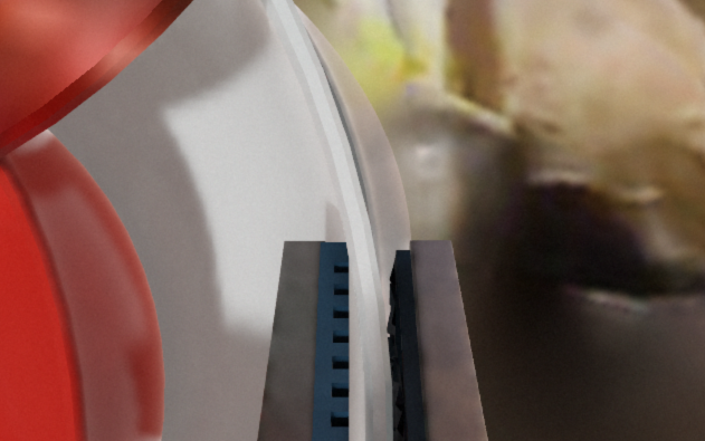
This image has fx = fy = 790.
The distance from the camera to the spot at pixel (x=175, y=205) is 174 millimeters.
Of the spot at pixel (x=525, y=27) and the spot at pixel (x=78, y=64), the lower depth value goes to the spot at pixel (x=78, y=64).
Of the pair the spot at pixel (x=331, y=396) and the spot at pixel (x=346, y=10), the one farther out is the spot at pixel (x=346, y=10).
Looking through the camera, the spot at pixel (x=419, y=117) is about 234 millimeters away.
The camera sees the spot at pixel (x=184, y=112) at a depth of 167 millimeters.
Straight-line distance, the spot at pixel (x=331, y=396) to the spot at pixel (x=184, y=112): 94 millimeters.
